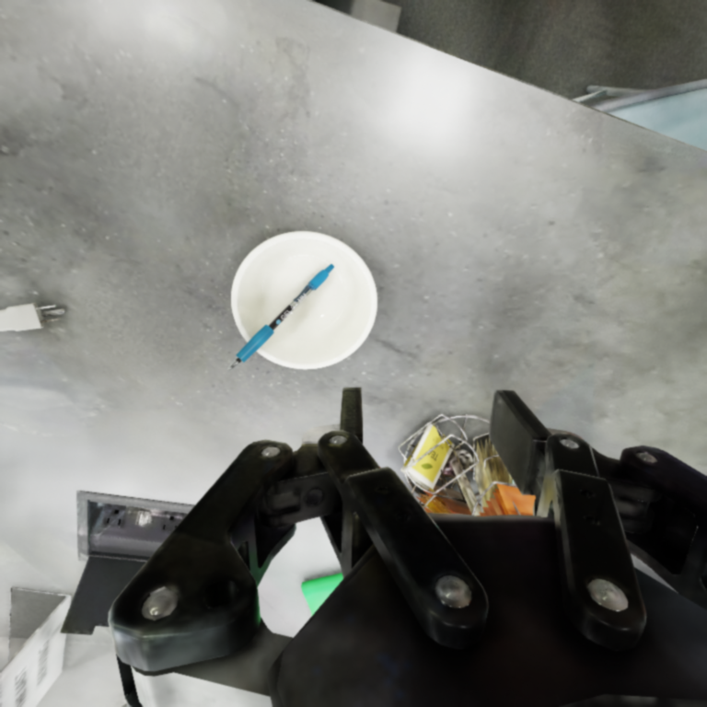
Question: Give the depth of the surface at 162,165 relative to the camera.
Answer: 37.7 centimetres

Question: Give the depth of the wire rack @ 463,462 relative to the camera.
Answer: 55.7 centimetres

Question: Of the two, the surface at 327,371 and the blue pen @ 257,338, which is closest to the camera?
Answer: The blue pen @ 257,338

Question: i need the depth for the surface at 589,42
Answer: 119.0 centimetres

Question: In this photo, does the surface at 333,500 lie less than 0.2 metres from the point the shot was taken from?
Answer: Yes

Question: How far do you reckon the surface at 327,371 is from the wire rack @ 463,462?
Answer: 22.6 centimetres

